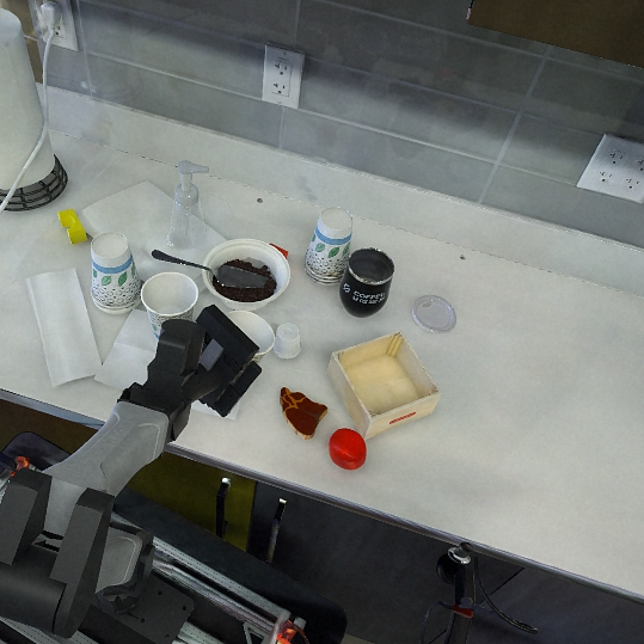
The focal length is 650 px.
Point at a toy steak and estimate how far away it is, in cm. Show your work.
Pixel: (296, 418)
Edges: (280, 404), (317, 424)
Span in pixels = sqrt((317 - 280)**2 + (424 - 404)**2) = 42 px
Real span ~ 6.7 cm
Distance from the camera = focal length * real span / span in pixels = 650 * 6.7 / 42 = 103.7 cm
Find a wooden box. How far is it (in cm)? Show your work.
Pixel: (397, 382)
Edges: (363, 341), (404, 423)
Span in pixels = sqrt((404 - 363)**2 + (423 - 341)**2) = 92 px
Real span ~ 14.7 cm
Distance from the camera = focal length * real span / span in pixels = 650 * 14.7 / 92 = 103.9 cm
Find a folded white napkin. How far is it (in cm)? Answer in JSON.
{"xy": [55, 307], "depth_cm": 111.2}
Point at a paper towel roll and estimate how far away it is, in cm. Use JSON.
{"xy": [4, 93], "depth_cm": 107.5}
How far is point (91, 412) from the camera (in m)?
1.008
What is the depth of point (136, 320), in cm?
111.8
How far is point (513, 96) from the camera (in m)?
1.078
